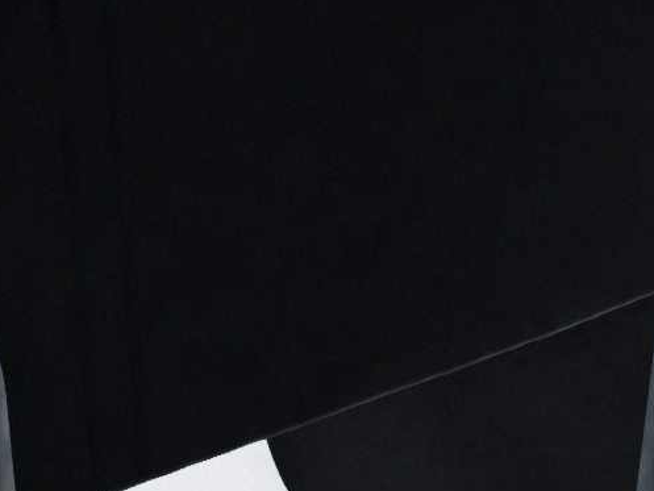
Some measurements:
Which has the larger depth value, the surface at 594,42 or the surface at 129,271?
The surface at 594,42.
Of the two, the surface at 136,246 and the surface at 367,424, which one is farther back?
The surface at 367,424.
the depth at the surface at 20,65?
10.2 cm.
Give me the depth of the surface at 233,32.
11.6 cm.
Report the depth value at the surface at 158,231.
11.4 cm.
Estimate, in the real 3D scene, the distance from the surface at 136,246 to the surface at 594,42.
7.0 cm.
